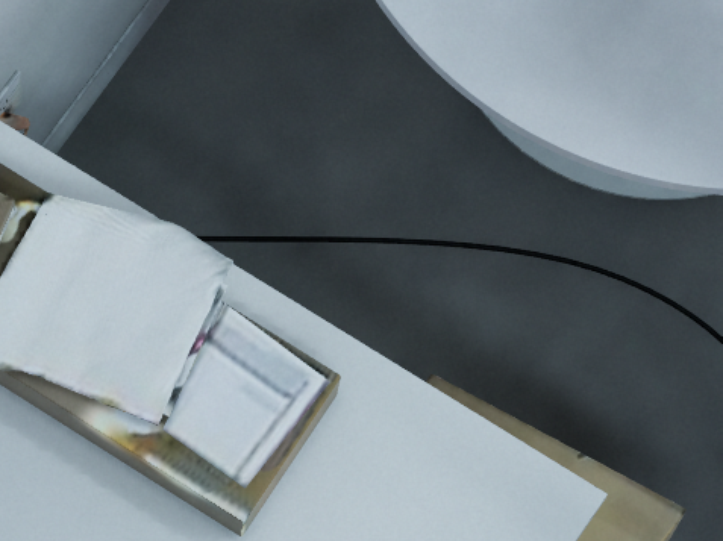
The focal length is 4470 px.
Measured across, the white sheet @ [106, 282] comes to 0.20m.
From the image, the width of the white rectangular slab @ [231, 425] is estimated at 0.12m.
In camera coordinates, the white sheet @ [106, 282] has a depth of 4.51m.
